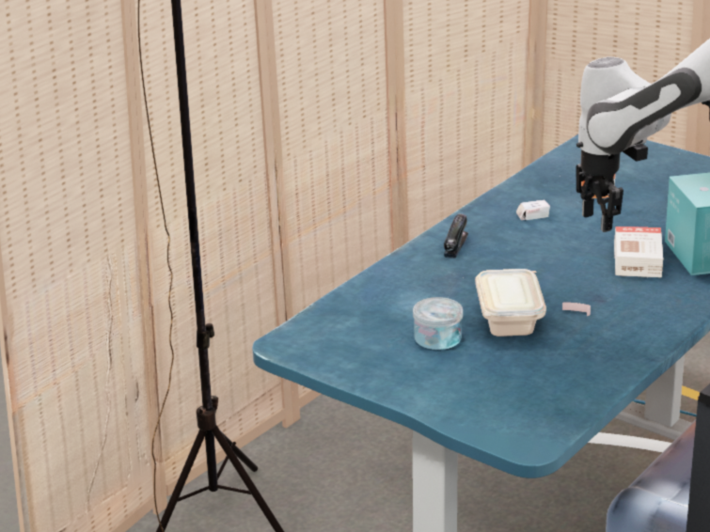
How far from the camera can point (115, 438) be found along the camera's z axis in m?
3.567

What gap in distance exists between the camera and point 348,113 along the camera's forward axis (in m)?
3.971

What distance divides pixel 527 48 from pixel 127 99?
1459 mm

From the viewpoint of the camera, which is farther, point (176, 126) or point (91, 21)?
point (176, 126)

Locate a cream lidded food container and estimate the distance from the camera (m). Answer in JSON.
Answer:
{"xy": [525, 322], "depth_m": 3.079}

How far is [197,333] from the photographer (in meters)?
3.450

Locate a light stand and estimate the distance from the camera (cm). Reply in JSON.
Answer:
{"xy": [209, 432], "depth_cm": 357.1}

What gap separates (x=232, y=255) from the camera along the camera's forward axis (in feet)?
12.291

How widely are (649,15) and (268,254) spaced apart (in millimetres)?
1249

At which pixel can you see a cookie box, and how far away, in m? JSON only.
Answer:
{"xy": [645, 257], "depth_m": 3.284}

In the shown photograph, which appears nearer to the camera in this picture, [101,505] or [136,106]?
[136,106]

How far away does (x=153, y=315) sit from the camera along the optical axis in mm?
3553

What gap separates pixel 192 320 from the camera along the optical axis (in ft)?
12.104

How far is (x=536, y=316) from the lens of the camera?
10.021 feet

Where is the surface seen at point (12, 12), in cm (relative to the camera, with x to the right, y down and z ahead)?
(-65.2, -48.3, 293.6)

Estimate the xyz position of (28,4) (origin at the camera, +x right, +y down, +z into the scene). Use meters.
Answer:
(-0.628, -0.504, 2.963)

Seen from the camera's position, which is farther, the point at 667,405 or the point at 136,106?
the point at 667,405

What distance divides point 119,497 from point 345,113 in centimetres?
112.2

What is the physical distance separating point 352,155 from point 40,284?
3.603ft

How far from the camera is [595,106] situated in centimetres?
278.1
